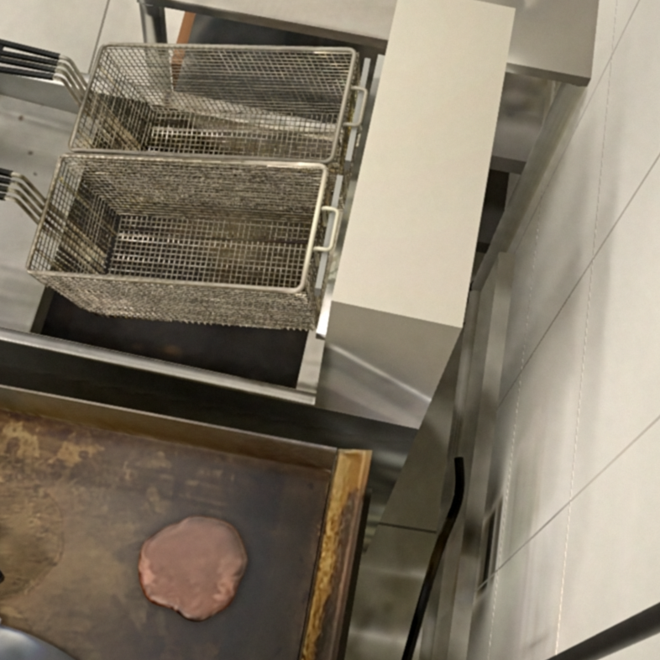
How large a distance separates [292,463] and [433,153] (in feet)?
1.42

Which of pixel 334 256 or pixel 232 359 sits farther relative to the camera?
pixel 232 359

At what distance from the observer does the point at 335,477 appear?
1.38 meters

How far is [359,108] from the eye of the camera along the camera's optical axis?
54.03 inches

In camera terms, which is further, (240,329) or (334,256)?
(240,329)

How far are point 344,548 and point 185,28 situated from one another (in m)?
1.20

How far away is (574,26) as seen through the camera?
1.78 metres

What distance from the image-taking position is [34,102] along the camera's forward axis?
5.597 feet

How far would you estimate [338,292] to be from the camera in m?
1.20

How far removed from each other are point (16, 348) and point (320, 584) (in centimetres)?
49.7

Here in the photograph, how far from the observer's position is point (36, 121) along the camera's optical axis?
169.9 centimetres

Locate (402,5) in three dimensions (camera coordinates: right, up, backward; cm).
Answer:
(8.2, 36.5, -134.3)

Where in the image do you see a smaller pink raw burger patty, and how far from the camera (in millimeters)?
[191, 582], 1406 millimeters

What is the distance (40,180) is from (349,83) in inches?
20.40

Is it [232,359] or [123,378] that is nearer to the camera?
[123,378]

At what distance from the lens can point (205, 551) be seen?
142.1 centimetres

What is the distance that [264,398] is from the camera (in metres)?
1.50

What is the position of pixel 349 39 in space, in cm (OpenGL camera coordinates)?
(2.9, 42.8, -176.0)
